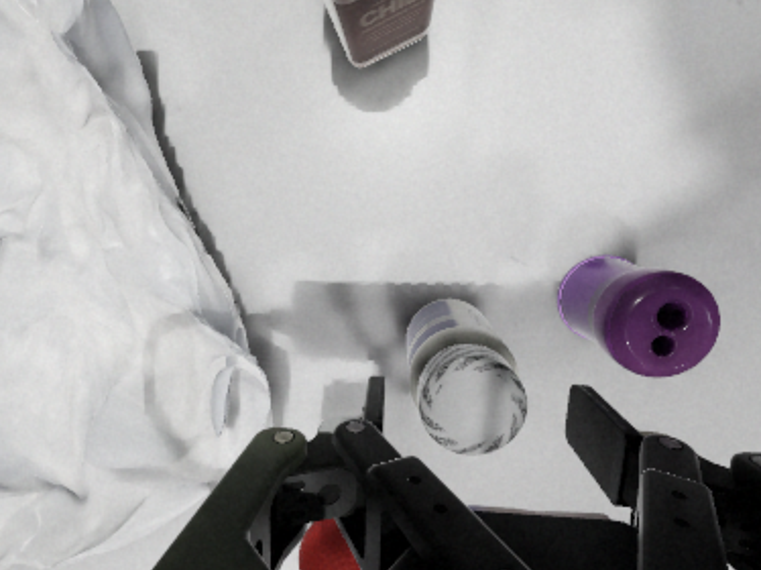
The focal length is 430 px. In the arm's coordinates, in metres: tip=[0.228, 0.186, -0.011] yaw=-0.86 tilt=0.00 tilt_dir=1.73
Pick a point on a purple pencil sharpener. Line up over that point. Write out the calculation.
Purple pencil sharpener: pixel (572, 314)
Spot straight below the gripper: (449, 337)
Error right in the image ≈ 0.059 m
Error up in the image ≈ 0.019 m
Image right, in the arm's axes = (cos(yaw), sin(yaw)) = (cos(-0.86), sin(-0.86)) = (0.652, -0.758)
Image up, in the arm's axes = (-sin(yaw), cos(yaw)) = (0.758, 0.652)
Move = error right × image right + error up × image up = 0.059 × (0.652, -0.758) + 0.019 × (0.758, 0.652) = (0.053, -0.032) m
New position = tip + move = (0.228, 0.186) + (0.053, -0.032) = (0.281, 0.154) m
Distance to move = √(0.053² + (-0.032)²) = 0.062 m
Lined up already (within 0.02 m)? 0.062 ≥ 0.02, so no
